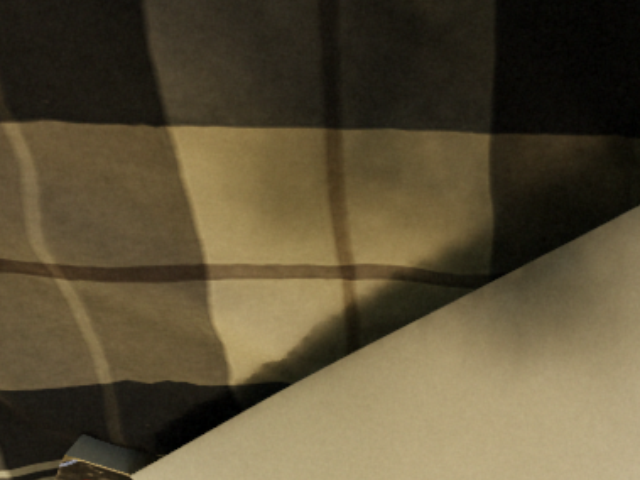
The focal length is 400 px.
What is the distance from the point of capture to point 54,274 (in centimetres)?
24.2

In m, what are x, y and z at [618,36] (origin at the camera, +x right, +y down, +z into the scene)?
(0.136, -0.090, 0.167)

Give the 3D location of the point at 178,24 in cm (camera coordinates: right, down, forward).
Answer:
(-5.4, -8.7, 19.0)

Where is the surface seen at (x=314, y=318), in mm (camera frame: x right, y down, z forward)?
(1, 48, 233)

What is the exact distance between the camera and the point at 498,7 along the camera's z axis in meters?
0.18

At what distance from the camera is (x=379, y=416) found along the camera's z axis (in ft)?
0.55

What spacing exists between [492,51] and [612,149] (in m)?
0.08

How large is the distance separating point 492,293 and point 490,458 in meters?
0.07

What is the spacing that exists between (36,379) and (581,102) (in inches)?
13.40

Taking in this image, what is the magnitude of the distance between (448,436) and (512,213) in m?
0.11

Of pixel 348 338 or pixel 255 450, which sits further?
pixel 348 338

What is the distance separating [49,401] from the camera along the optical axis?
0.27 metres

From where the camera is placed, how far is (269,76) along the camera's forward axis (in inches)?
7.58

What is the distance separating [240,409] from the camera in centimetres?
25.7

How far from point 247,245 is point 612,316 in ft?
0.58

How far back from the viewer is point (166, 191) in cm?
22.4

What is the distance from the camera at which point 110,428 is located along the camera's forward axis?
264 mm

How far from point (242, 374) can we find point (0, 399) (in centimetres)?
15.1

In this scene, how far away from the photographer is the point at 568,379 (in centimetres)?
13.0
